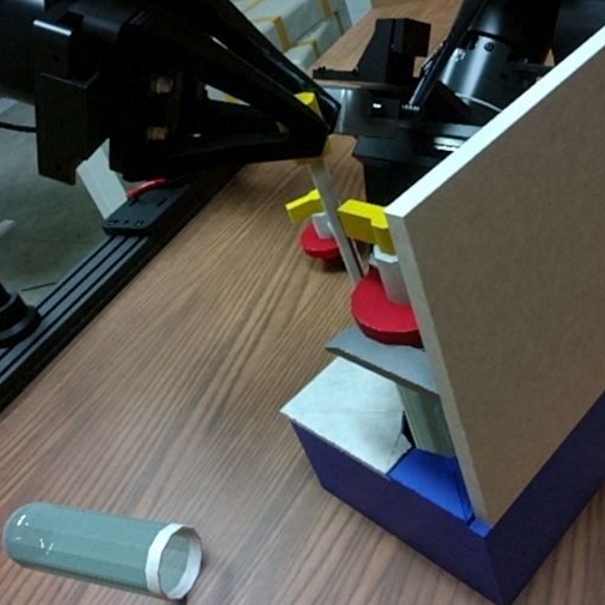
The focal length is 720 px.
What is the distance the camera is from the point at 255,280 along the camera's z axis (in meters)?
0.61

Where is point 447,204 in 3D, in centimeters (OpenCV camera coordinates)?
(4.4, -3.0, 21.9)

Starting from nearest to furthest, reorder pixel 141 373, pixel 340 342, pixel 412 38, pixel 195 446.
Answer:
pixel 340 342, pixel 412 38, pixel 195 446, pixel 141 373

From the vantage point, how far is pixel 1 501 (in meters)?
0.50

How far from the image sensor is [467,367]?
0.25 meters

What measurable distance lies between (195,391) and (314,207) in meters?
0.17

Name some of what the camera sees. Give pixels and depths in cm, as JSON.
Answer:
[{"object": "test tube", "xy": [68, 544], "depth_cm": 39.7}]

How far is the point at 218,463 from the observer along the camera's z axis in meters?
0.46

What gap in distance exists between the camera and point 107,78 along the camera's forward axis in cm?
26.6

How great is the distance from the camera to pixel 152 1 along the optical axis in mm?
272

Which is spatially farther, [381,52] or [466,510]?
[381,52]

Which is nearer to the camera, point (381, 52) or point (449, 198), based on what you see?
point (449, 198)

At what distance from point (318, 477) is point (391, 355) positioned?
0.15 metres

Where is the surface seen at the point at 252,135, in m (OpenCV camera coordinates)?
(-0.021, -0.068, 0.296)

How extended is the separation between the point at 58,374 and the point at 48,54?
0.40m

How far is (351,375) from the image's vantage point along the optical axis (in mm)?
387

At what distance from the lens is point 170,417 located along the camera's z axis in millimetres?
510

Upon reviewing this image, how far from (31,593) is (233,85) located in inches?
12.79
